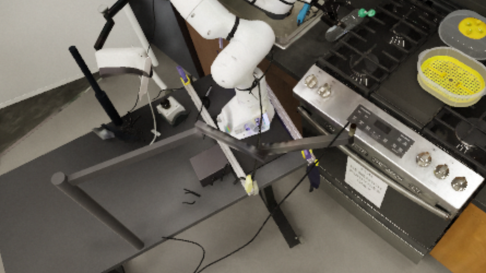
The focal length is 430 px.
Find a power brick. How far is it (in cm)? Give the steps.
Pixel: (211, 166)
Edge pixels: (195, 173), (225, 157)
Apparent size = sqrt((225 - 195)^2 + (173 - 157)^2) = 34 px
True size: about 12.2 cm
Depth = focal length * true size / apparent size = 430 * 12.2 / 34 = 154.3 cm
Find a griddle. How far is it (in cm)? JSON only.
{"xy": [401, 84], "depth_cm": 158.2}
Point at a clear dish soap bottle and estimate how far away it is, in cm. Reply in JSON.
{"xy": [353, 20], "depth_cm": 164.2}
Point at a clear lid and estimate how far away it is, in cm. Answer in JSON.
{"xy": [452, 27], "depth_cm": 160.8}
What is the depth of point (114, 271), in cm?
217.2
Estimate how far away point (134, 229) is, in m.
1.515
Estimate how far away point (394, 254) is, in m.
2.279
